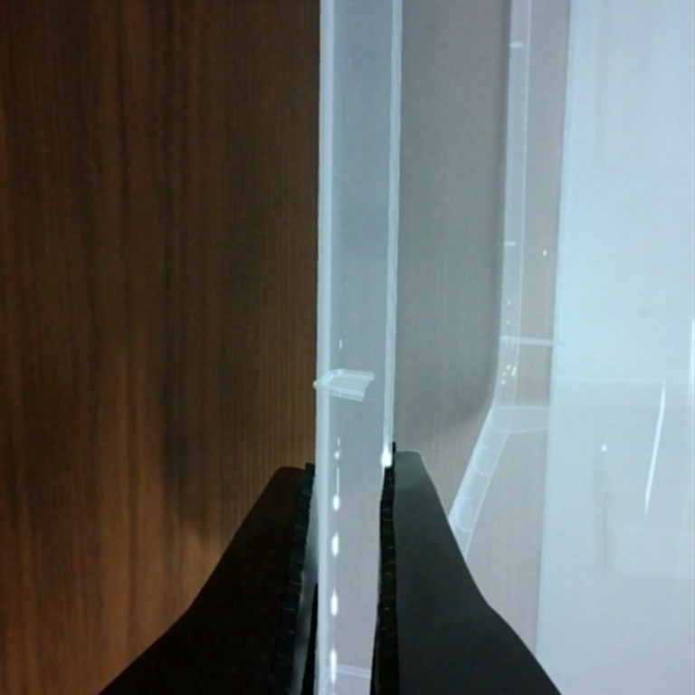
Given the spot at x=317, y=271 and the spot at x=102, y=575, return the one farther from the camera. -> the spot at x=317, y=271
Given the spot at x=140, y=54 and the spot at x=304, y=145, return the one farther from the camera. -> the spot at x=304, y=145
At what distance from the camera does the spot at x=115, y=368 appear, in cm? No need to be exact. -> 13 cm
Depth reading at the spot at x=128, y=459, in cm? No need to be exact. -> 13 cm
Could you estimate how far the spot at x=185, y=401 is from the camera, in cm? No need to be exact. -> 14 cm
